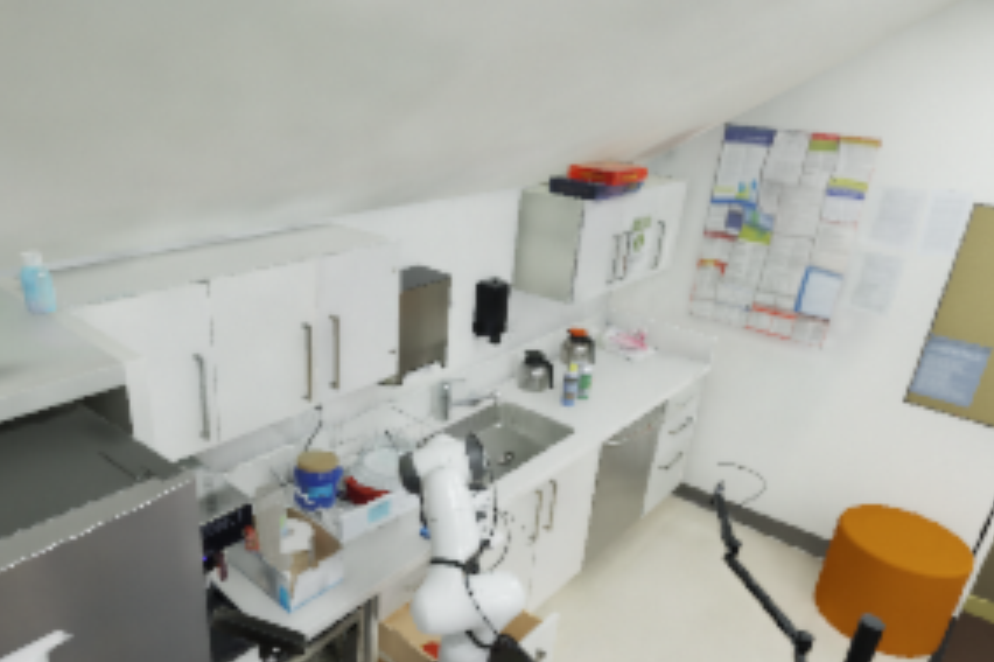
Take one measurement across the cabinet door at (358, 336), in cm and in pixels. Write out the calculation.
True size: about 44.8 cm
Edges: (358, 248), (358, 387)
Size in the image = 387 - 248 = 139 px
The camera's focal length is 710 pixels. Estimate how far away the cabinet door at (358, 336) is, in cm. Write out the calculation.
Distance = focal length * true size / size in the image = 710 * 44.8 / 139 = 228.8 cm
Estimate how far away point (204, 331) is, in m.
1.788
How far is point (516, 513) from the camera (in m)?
2.742
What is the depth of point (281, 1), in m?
1.029
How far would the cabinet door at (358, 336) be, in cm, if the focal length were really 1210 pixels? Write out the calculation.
Distance = focal length * true size / size in the image = 1210 * 44.8 / 139 = 390.0 cm
